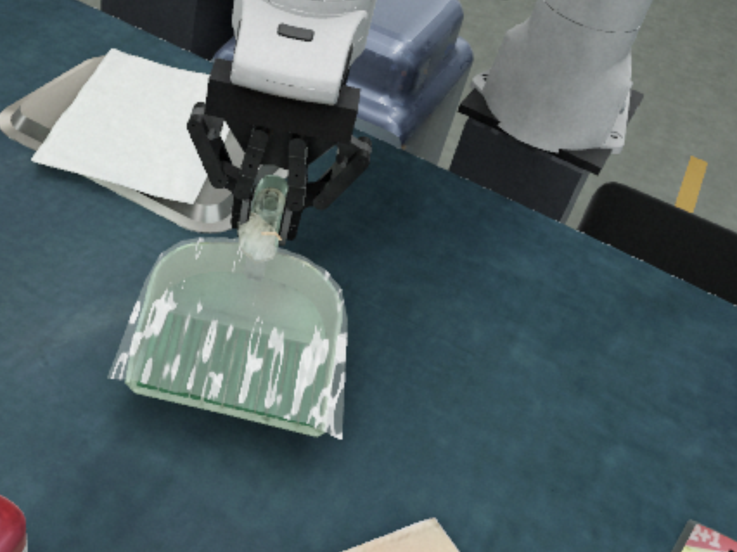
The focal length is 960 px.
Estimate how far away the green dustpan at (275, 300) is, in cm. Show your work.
Actual size ~ 14.4 cm
Opposite edges: (150, 271), (347, 318)
Size in pixels = sqrt((347 - 150)**2 + (318 - 271)**2) = 203 px
Distance from the camera = focal length * actual size / size in pixels = 960 * 14.4 / 203 = 68.1 cm
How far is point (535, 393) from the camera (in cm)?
78.3
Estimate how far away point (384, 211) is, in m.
0.919
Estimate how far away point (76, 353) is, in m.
0.719
